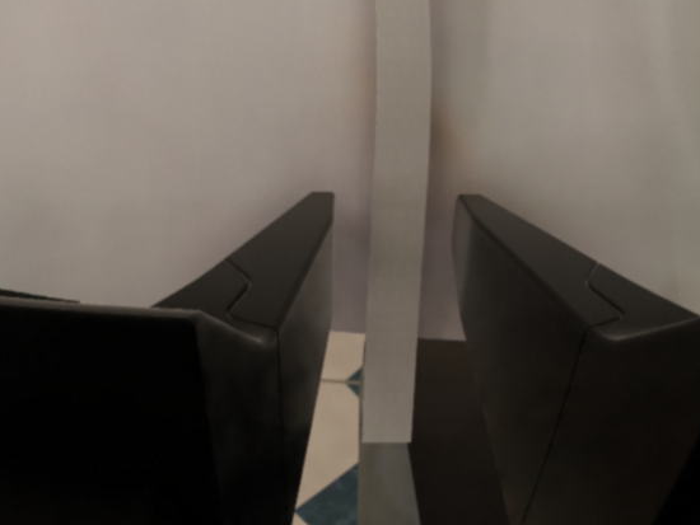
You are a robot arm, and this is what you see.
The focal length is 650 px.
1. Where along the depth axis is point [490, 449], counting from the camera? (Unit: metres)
About 0.187 m from the camera.
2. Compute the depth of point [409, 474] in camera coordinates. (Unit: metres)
Its depth is about 0.174 m.
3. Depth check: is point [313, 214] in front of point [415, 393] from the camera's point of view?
Yes.
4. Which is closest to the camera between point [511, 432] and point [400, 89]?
I'd say point [511, 432].
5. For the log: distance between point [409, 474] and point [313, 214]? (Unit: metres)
My estimate is 0.105 m.
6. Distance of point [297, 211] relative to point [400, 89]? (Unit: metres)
I'd say 0.029 m.
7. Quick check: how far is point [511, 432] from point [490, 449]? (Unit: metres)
Best guess: 0.112 m.
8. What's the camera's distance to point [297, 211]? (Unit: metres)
It's about 0.096 m away.
